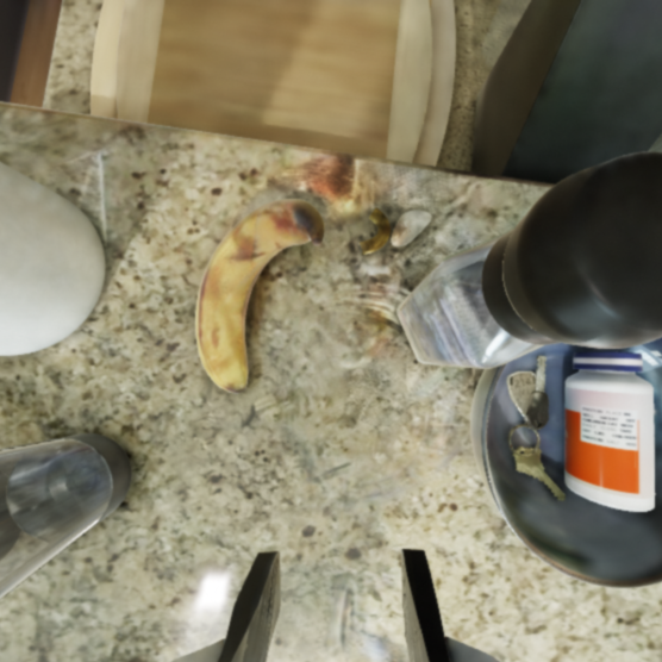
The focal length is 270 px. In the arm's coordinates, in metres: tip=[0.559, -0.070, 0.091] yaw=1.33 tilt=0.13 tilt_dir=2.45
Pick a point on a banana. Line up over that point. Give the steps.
Banana: at (297, 218)
Going straight down, the gripper lands at: (346, 441)
Error right in the picture ≈ -0.036 m
Error up in the picture ≈ 0.171 m
Picture right, in the arm's axes = (cos(yaw), sin(yaw)) = (cos(1.33), sin(1.33)) = (0.238, 0.971)
Picture up, in the arm's axes = (-sin(yaw), cos(yaw)) = (-0.971, 0.238)
Move = error right · picture right + error up · picture up = -0.036 · (0.238, 0.971) + 0.171 · (-0.971, 0.238) = (-0.175, 0.006) m
Goal = tip + move = (0.559, -0.070) + (-0.175, 0.006) = (0.384, -0.064) m
Distance to move = √((-0.175)² + 0.006²) = 0.175 m
Lined up already (within 0.02 m)? 0.175 ≥ 0.02, so no
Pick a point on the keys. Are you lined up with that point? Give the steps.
Keys: at (536, 411)
Going straight down, the gripper lands at: (346, 441)
Error right in the picture ≈ 0.155 m
Error up in the picture ≈ 0.027 m
Picture right, in the arm's axes = (cos(yaw), sin(yaw)) = (cos(1.33), sin(1.33)) = (0.238, 0.971)
Picture up, in the arm's axes = (-sin(yaw), cos(yaw)) = (-0.971, 0.238)
Move = error right · picture right + error up · picture up = 0.155 · (0.238, 0.971) + 0.027 · (-0.971, 0.238) = (0.011, 0.157) m
Goal = tip + move = (0.559, -0.070) + (0.011, 0.157) = (0.570, 0.087) m
Distance to move = √(0.011² + 0.157²) = 0.157 m
Lined up (within 0.02 m)? 0.157 ≥ 0.02, so no
